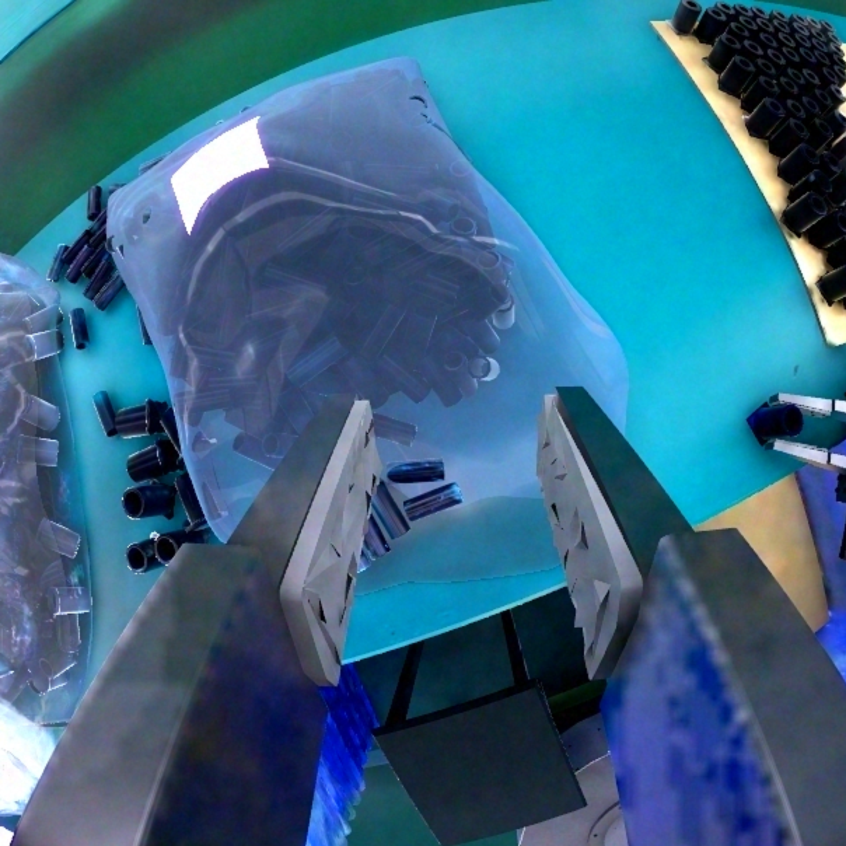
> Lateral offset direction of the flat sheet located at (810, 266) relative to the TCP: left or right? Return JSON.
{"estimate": "right"}
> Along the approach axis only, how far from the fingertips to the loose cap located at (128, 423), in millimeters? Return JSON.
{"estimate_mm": 158}
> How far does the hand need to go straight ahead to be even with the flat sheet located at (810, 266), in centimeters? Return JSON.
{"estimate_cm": 21.6}
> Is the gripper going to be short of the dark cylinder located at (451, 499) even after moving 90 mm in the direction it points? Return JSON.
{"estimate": true}
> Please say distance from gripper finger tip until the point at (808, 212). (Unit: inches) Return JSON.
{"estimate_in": 12.7}
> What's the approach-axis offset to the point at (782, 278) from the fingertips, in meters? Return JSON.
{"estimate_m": 0.215}
